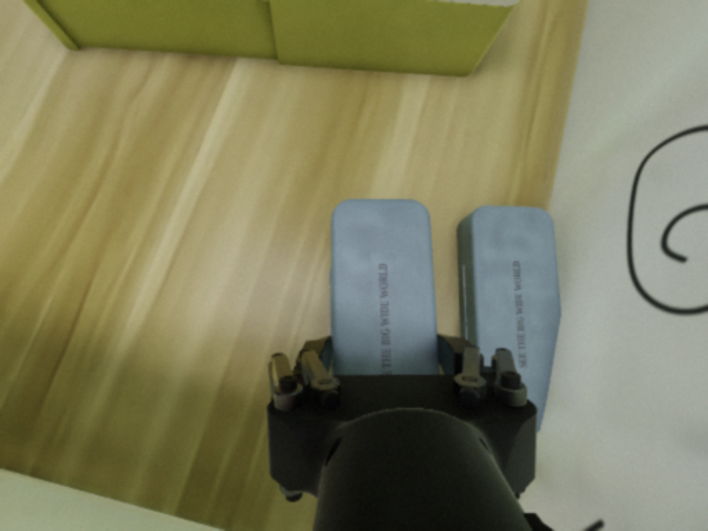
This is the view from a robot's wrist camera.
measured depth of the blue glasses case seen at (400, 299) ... 0.206 metres
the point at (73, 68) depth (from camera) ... 0.278 metres
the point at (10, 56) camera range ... 0.275 metres
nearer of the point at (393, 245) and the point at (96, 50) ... the point at (393, 245)
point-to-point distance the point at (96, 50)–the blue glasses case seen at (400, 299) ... 0.335 metres
